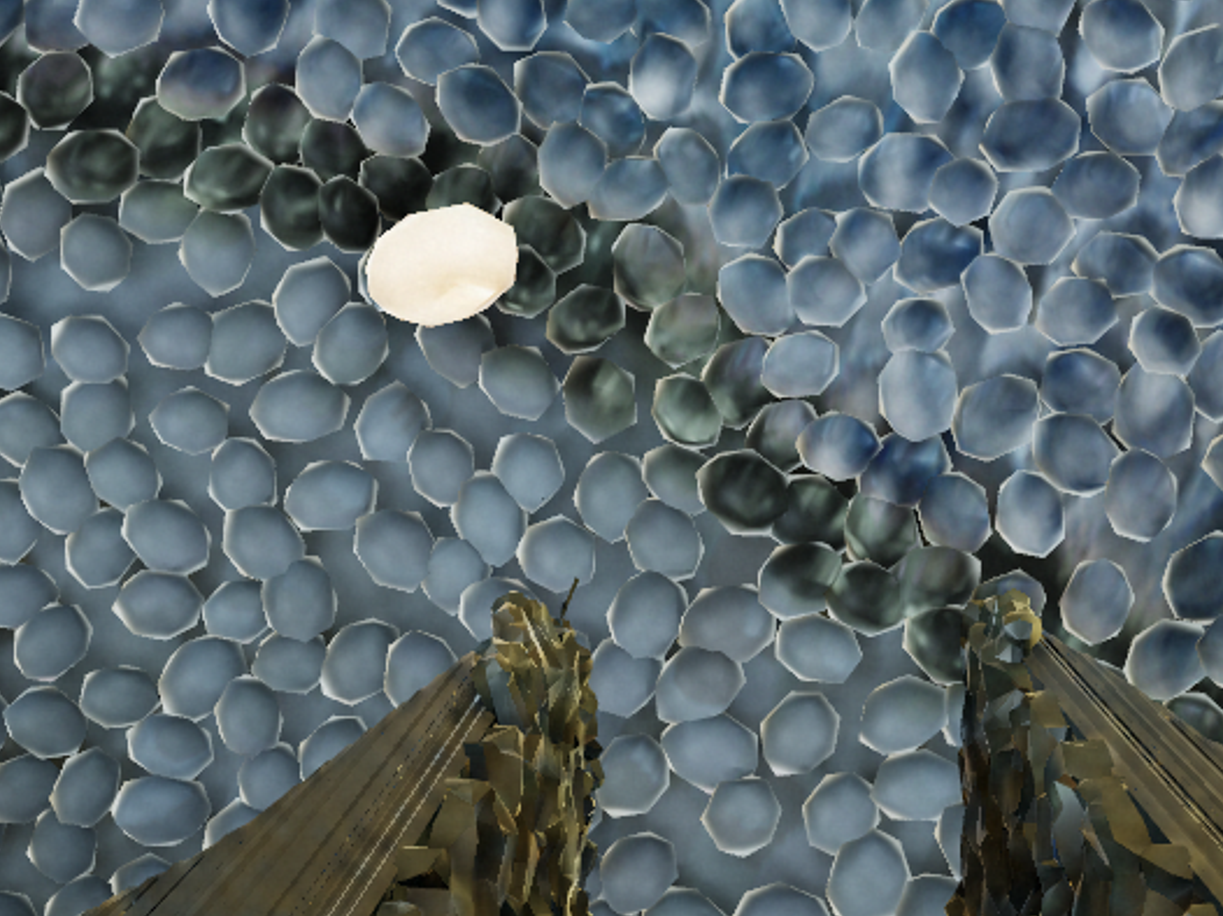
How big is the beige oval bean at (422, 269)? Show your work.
Physical size ≈ 1.5 cm
Opposite edges: (367, 281), (516, 251)
Apparent size = √((516 − 367)² + (281 − 251)²) = 152 px
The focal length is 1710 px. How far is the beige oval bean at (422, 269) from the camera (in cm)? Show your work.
Depth = focal length × physical size / apparent size = 1710 × 1.5 / 152 = 16.9 cm
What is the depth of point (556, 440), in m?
0.18
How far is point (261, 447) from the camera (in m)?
0.18
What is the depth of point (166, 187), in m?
0.18
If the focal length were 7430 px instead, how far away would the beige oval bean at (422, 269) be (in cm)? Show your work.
Depth = focal length × physical size / apparent size = 7430 × 1.5 / 152 = 73.3 cm
